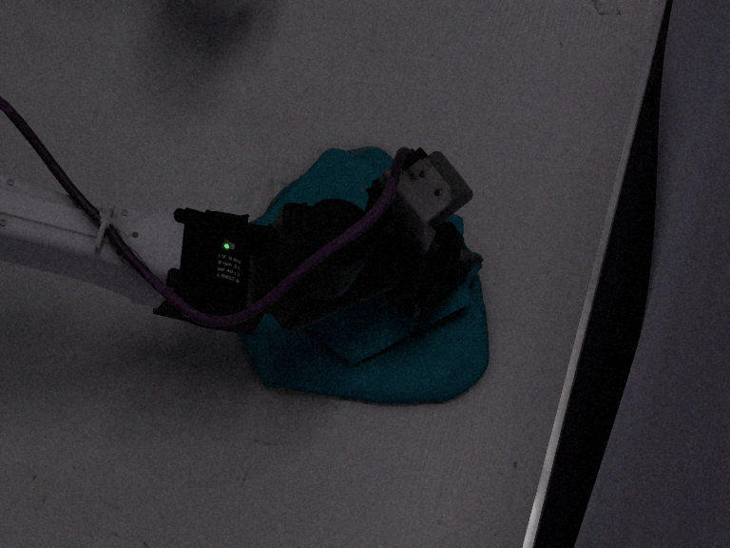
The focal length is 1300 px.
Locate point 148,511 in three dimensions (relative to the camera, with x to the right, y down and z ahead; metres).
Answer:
(-0.179, 0.196, 1.076)

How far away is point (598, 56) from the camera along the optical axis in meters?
1.312

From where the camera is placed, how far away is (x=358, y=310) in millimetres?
1150

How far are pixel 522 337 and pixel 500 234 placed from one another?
0.348ft

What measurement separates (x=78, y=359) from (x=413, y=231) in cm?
32.7

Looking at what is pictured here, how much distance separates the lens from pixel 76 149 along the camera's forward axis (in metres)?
1.237

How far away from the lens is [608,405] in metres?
1.953

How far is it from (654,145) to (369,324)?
45.99 inches

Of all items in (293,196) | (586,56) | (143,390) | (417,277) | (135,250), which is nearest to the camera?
(135,250)

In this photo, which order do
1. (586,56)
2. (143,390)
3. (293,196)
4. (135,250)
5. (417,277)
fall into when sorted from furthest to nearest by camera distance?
1. (586,56)
2. (293,196)
3. (143,390)
4. (417,277)
5. (135,250)

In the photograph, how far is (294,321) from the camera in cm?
101.8

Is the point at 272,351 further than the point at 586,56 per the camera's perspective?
No

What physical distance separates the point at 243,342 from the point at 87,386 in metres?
0.139

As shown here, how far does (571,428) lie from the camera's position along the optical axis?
1934mm

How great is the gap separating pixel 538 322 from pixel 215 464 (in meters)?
0.314

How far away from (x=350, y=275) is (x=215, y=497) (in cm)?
24.8

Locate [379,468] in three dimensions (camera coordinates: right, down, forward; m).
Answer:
(0.012, 0.164, 1.101)

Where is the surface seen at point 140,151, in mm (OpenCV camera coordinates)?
(-214, -116, 1239)

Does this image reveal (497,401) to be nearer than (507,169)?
Yes

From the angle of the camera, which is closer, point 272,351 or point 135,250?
point 135,250

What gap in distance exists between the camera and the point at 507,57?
1.307m

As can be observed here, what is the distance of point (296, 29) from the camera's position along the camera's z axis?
51.72 inches

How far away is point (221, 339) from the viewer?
1.151 meters
